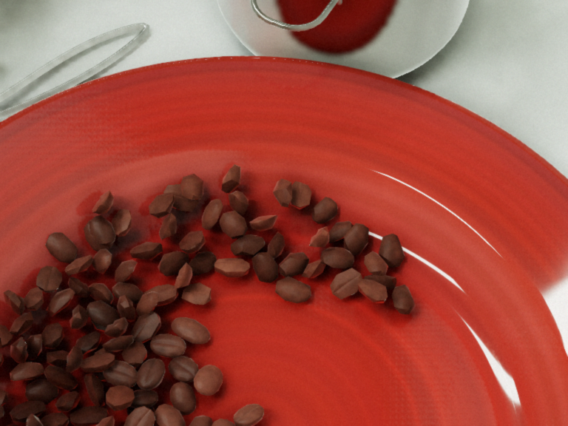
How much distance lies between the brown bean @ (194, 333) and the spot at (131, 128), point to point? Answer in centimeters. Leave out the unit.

7

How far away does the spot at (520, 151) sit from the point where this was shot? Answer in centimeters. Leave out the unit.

60

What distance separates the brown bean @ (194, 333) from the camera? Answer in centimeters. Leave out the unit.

58

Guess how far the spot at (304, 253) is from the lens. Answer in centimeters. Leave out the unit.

60

